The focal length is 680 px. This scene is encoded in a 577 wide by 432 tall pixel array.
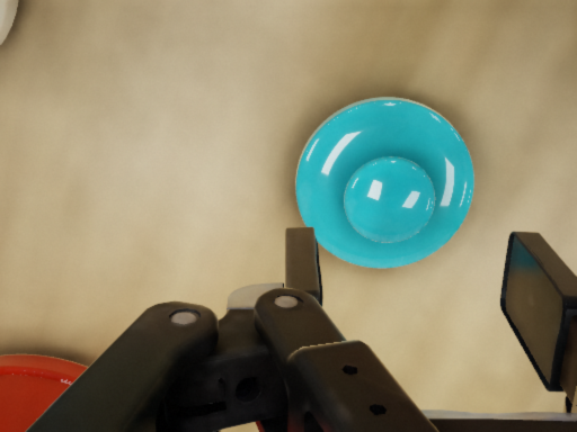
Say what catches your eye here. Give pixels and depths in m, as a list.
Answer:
- teal kettle lid [389, 178]: 0.199 m

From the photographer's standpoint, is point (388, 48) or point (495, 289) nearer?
point (388, 48)

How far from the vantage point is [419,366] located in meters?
0.25

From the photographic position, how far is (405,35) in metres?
0.21

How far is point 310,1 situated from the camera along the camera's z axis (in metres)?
0.20

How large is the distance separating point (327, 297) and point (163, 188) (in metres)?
0.07

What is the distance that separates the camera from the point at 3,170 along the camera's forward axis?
0.22 m

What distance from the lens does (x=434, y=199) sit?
0.20m

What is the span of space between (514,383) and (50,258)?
0.17 meters

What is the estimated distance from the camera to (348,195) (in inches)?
7.98

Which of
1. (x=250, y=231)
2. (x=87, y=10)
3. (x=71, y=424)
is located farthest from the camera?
(x=250, y=231)

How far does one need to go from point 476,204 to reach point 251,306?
120 mm

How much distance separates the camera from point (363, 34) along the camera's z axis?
0.21 metres

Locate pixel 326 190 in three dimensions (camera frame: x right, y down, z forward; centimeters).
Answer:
(1.2, -0.8, 21.3)

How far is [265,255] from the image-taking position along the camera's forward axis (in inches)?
9.28

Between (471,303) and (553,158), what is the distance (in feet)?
0.19

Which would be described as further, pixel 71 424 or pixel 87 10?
pixel 87 10

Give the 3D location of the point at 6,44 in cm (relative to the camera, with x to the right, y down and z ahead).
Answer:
(-8.6, -5.3, 20.9)
